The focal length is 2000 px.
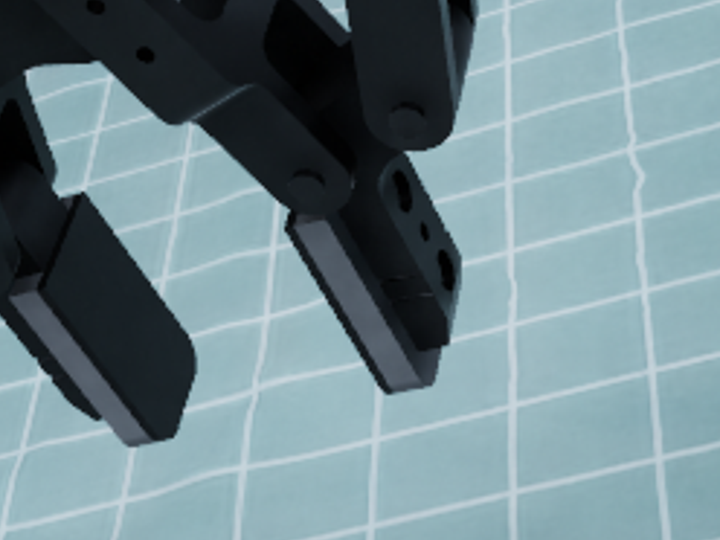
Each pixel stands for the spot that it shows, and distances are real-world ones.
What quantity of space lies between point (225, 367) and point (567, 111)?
0.536 ft

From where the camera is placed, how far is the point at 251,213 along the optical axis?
2.589 feet

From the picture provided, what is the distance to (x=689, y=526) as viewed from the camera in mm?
586

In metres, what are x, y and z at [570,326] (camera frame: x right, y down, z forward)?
(0.071, 0.019, 0.670)

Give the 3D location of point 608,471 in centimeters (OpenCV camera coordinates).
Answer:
(7.7, 6.2, 61.5)

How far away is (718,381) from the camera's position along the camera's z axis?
2.051ft

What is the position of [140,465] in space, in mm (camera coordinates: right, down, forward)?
(-77, 69, 701)

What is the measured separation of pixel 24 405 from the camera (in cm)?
75.4

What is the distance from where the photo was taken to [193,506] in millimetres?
675

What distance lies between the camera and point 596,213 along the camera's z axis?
0.709 meters

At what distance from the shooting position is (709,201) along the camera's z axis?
690mm

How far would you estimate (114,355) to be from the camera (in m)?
0.309

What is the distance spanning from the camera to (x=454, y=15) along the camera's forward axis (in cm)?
26.9
